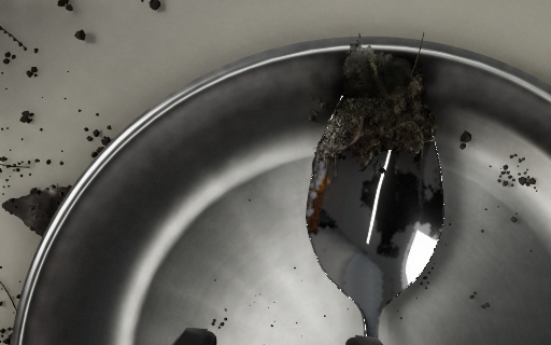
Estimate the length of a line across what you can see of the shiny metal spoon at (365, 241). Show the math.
Actual size ~ 3.8 cm
Opposite edges: (314, 252), (443, 225)
Size in pixels = sqrt((443 - 314)**2 + (252 - 225)**2) = 132 px
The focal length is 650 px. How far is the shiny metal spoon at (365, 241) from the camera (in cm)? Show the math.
Depth = focal length * actual size / size in pixels = 650 * 3.8 / 132 = 18.7 cm
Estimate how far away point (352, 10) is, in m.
0.19
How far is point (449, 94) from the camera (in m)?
0.18
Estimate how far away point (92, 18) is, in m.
0.19
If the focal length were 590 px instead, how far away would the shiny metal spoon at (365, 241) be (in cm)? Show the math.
Depth = focal length * actual size / size in pixels = 590 * 3.8 / 132 = 17.0 cm
